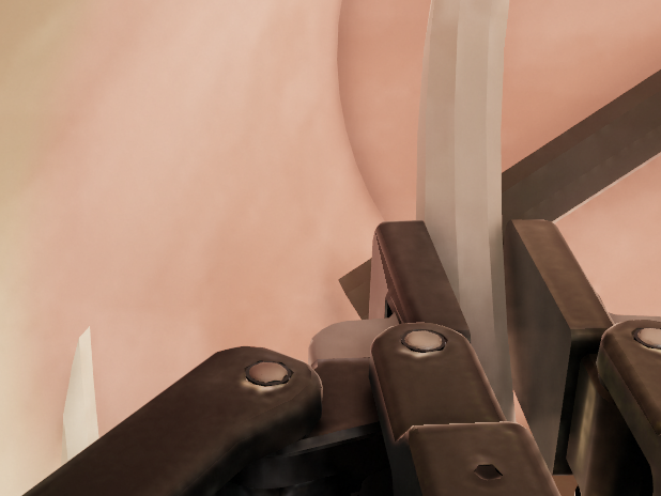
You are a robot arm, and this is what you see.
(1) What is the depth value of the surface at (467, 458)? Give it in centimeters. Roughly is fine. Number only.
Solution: 10
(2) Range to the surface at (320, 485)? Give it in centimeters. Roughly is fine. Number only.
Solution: 12
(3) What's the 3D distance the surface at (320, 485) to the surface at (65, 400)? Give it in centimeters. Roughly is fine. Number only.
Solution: 4
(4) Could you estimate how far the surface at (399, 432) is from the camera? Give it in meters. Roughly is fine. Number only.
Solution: 0.11
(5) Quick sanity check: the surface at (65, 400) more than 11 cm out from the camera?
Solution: Yep.
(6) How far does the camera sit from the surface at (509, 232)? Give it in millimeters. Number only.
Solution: 166
